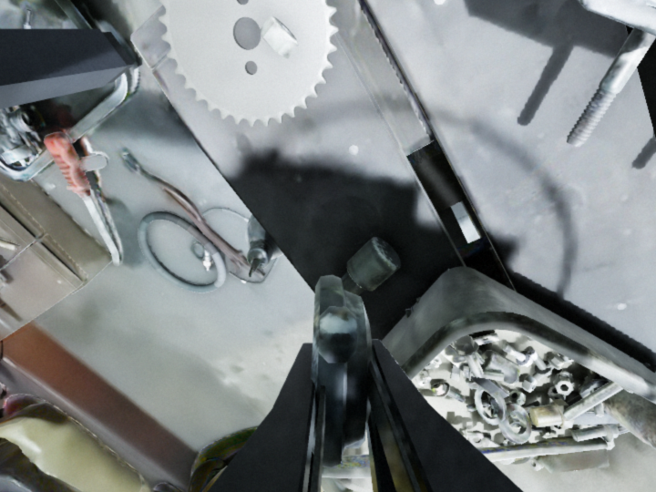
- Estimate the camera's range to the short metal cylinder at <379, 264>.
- 17.3 cm
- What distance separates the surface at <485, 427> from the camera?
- 24.9 cm
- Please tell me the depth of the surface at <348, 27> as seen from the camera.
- 15.9 cm
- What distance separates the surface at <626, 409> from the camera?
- 18.5 cm
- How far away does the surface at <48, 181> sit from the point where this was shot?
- 56.4 cm
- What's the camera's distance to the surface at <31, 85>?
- 30.0 cm
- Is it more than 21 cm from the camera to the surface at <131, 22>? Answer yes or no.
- yes
